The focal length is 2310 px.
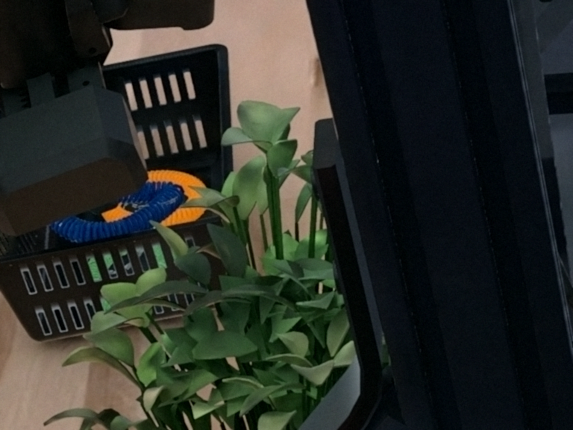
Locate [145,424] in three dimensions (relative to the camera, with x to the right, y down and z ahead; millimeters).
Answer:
(-38, 57, 625)

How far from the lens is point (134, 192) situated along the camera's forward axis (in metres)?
0.897

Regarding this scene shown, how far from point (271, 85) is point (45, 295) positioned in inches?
8.90

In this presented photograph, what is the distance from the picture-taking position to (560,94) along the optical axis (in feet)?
8.347

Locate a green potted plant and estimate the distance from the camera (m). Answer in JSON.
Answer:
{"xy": [257, 323], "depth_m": 0.618}

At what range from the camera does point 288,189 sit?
3.499 feet

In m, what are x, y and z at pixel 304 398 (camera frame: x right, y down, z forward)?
(0.005, 0.048, 0.599)

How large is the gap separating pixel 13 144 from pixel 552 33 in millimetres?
1804

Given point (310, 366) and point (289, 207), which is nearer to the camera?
point (310, 366)

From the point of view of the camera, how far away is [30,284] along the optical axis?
1.021 metres

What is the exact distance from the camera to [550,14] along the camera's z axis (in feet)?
8.632

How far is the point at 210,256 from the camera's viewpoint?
0.965 m

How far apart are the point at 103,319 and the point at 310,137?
47.1 centimetres

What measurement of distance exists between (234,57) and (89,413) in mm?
570

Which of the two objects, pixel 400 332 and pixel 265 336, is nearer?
pixel 400 332

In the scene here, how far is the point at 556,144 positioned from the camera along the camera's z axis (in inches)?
104.42

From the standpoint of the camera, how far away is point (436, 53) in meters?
0.469

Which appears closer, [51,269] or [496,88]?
[496,88]
